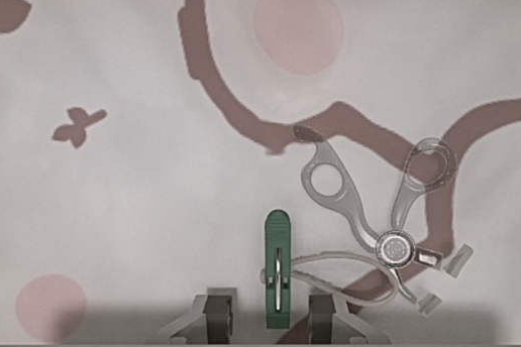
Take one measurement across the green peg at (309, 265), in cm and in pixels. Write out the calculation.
True size ≈ 4.8 cm
Edge pixels: (260, 271), (371, 258)
Size in pixels = √((371 − 260)² + (271 − 258)²) = 112 px
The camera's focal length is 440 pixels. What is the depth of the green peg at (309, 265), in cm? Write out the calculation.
Distance from the camera = focal length × true size ÷ size in pixels = 440 × 4.8 ÷ 112 = 18.9 cm
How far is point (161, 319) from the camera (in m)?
0.203
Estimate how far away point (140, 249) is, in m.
0.205
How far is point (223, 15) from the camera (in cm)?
20.4
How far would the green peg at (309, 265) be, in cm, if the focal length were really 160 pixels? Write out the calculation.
Distance from the camera = focal length × true size ÷ size in pixels = 160 × 4.8 ÷ 112 = 6.9 cm
